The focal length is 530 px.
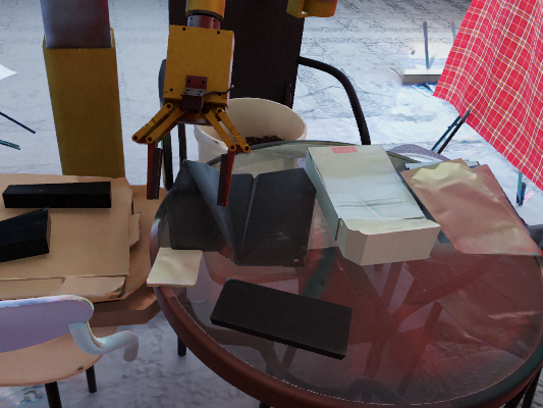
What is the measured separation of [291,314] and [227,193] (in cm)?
17.4

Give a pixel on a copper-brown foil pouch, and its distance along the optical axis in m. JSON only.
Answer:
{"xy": [474, 207], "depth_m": 0.782}

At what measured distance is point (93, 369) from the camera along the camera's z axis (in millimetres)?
1286

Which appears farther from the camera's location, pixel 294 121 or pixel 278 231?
pixel 294 121

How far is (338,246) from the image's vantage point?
78.0 cm

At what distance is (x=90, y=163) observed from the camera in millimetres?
1366

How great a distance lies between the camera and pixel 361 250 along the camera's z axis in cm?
73.5

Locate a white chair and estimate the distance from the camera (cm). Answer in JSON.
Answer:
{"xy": [6, 330], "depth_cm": 64.7}

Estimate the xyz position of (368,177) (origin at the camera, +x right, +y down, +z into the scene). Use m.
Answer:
(0.154, -0.041, 0.842)

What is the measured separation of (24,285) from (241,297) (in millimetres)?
395

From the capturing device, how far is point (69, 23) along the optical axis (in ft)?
3.815

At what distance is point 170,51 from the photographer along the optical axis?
2.207 ft

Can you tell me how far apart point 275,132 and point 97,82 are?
0.439 metres

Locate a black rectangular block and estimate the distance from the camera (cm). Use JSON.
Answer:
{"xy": [82, 200], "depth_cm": 97.9}

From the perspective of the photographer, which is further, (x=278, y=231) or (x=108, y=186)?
(x=108, y=186)

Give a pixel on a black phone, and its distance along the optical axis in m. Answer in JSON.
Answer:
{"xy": [309, 315], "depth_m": 0.650}

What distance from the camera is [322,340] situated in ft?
2.037

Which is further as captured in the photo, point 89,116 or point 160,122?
point 89,116

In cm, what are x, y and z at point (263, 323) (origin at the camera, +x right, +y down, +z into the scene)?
(-1.0, 14.3, 63.2)

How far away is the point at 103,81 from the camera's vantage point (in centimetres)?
124.9

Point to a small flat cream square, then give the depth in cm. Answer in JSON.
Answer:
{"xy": [174, 261], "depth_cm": 71.1}

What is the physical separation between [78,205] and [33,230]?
117mm
